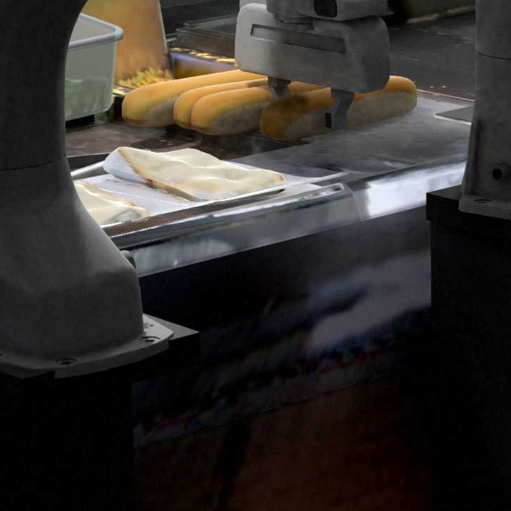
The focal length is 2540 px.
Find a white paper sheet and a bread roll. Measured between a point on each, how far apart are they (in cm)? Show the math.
White paper sheet: at (155, 211), depth ≈ 237.6 cm
Bread roll: at (213, 108), depth ≈ 266.5 cm
Difference in the image plane ≈ 12.4 cm
Depth difference = 266.5 − 237.6 = 28.9 cm
Distance = √(difference in the image plane² + depth difference²) = √(12.4² + 28.9²) = 31.4 cm
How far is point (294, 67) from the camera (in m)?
2.650
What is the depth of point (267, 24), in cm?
266.8
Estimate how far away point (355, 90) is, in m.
2.591
